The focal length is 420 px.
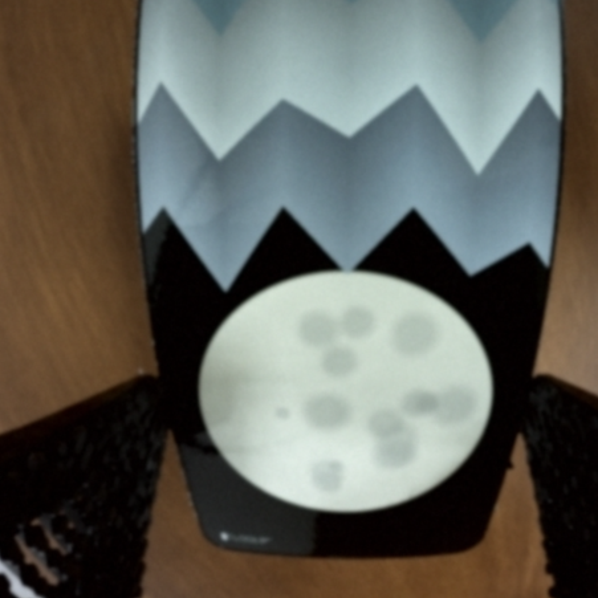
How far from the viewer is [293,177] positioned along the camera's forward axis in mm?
61

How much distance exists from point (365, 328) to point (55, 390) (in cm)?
17.8

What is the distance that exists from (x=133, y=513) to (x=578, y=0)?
0.212 meters

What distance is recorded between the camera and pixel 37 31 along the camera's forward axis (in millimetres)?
123

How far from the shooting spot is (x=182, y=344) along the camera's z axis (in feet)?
0.240

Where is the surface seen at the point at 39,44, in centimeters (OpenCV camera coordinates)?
(-11.0, -9.9, 12.5)

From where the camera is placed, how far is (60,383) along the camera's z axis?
178 millimetres

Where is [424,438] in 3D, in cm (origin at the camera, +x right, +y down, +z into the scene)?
(2.4, 2.7, 7.5)

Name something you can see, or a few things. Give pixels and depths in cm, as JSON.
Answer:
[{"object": "phone", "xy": [350, 398], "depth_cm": 7.3}]

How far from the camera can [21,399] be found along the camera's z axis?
0.185 meters

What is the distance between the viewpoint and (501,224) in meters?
0.059

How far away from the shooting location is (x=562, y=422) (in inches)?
2.33

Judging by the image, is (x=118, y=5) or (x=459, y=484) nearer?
(x=459, y=484)

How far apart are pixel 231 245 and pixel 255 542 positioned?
0.074 metres

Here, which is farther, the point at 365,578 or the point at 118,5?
the point at 365,578

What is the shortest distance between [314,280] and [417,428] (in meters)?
0.035

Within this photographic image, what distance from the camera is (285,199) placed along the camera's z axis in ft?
0.204

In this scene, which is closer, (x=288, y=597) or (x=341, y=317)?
(x=341, y=317)
